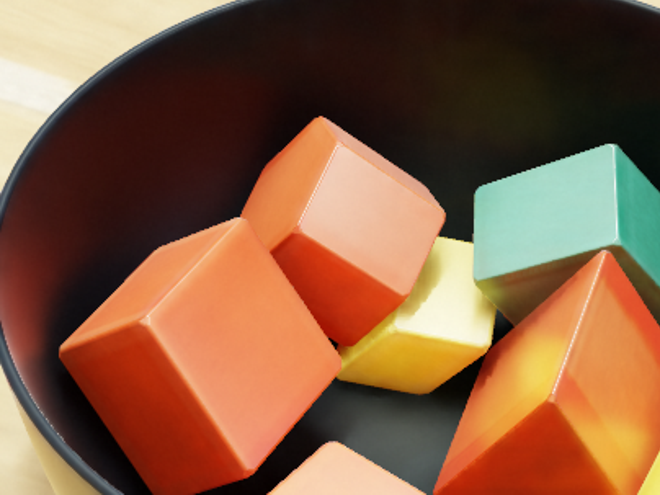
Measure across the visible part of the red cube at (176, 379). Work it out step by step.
Real size ≈ 4.5 cm
Endpoints: (107, 427), (298, 296)
Size in pixels = √((298 − 107)² + (427 − 296)²) = 232 px
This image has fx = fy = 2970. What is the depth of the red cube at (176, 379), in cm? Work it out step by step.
Distance = focal length × real size ÷ size in pixels = 2970 × 4.5 ÷ 232 = 57.6 cm
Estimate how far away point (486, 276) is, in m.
0.587
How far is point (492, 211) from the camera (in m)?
0.594
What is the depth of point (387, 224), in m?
0.588
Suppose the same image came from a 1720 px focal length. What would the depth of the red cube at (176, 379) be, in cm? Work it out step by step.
Distance = focal length × real size ÷ size in pixels = 1720 × 4.5 ÷ 232 = 33.4 cm
